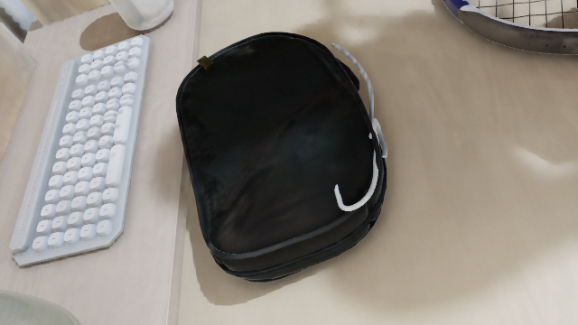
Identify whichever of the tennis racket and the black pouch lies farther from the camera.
The tennis racket.
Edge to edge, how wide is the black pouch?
About 149 mm.
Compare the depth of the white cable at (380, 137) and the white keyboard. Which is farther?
The white keyboard.
